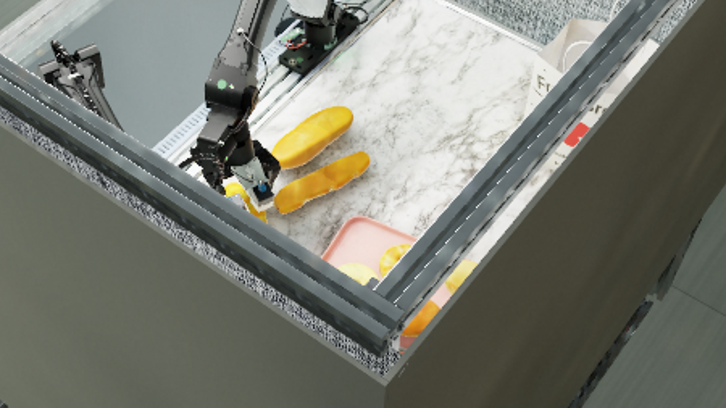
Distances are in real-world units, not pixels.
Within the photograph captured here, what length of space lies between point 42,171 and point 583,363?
3.394 ft

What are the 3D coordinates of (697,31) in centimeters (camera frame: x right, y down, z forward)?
(32.9, -17.0, 107.2)

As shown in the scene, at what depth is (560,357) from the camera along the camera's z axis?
1447 millimetres

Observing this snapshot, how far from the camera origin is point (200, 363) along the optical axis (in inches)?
39.34

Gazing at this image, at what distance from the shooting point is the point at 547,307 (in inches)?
45.84

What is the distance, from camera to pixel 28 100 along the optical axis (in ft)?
2.924

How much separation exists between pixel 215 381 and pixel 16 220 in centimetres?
26.6

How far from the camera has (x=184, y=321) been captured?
3.115ft

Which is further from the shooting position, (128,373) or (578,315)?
(578,315)

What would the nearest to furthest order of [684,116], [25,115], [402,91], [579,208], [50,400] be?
[25,115] → [579,208] → [684,116] → [50,400] → [402,91]

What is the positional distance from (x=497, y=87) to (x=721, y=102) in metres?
0.732

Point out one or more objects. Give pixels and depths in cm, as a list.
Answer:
- golden orange bread [304, 134]: 202.7 cm

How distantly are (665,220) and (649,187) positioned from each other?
31.9 centimetres

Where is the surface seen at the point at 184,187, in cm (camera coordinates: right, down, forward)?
(-14.2, -1.3, 84.7)

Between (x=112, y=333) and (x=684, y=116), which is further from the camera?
(x=684, y=116)

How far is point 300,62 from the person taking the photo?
218.5cm

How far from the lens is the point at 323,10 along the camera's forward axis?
2.087 metres

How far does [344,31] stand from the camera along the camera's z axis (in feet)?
7.360
